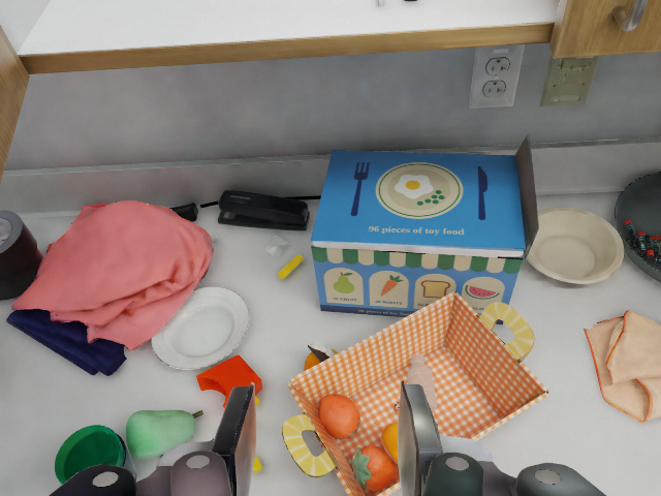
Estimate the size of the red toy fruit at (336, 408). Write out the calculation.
True span ≈ 5.9 cm
Opposite edges: (329, 394), (350, 436)
Span in the image = sqrt((350 - 329)^2 + (436 - 394)^2) = 47 px
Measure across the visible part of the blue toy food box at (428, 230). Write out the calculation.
True span ≈ 30.0 cm
Opposite edges: (310, 240), (538, 221)
Span in the image = sqrt((538 - 310)^2 + (240 - 221)^2) = 229 px
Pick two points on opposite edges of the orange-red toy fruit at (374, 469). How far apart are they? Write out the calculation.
True span ≈ 5.5 cm
Opposite edges: (358, 449), (387, 486)
Span in the image = sqrt((387 - 358)^2 + (486 - 449)^2) = 47 px
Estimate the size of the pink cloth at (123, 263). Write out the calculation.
True span ≈ 23.0 cm
Opposite edges: (86, 325), (160, 205)
Span in the image = sqrt((160 - 86)^2 + (325 - 205)^2) = 141 px
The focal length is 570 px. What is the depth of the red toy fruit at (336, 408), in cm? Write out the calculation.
Depth = focal length * true span / span in the image = 570 * 5.9 / 47 = 71.6 cm
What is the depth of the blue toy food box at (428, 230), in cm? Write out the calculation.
Depth = focal length * true span / span in the image = 570 * 30.0 / 229 = 74.7 cm
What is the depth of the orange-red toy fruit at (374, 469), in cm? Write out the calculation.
Depth = focal length * true span / span in the image = 570 * 5.5 / 47 = 66.7 cm
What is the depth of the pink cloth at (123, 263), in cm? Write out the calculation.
Depth = focal length * true span / span in the image = 570 * 23.0 / 141 = 93.0 cm
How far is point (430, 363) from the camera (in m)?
0.831
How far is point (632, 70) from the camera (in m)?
0.856
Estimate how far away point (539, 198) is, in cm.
102.4
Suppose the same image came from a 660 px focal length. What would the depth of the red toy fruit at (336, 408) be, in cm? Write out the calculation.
Depth = focal length * true span / span in the image = 660 * 5.9 / 47 = 82.9 cm
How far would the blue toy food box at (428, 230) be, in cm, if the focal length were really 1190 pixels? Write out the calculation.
Depth = focal length * true span / span in the image = 1190 * 30.0 / 229 = 155.9 cm
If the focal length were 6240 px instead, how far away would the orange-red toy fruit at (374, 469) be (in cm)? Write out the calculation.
Depth = focal length * true span / span in the image = 6240 * 5.5 / 47 = 730.2 cm
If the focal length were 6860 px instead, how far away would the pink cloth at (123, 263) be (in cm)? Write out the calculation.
Depth = focal length * true span / span in the image = 6860 * 23.0 / 141 = 1119.0 cm
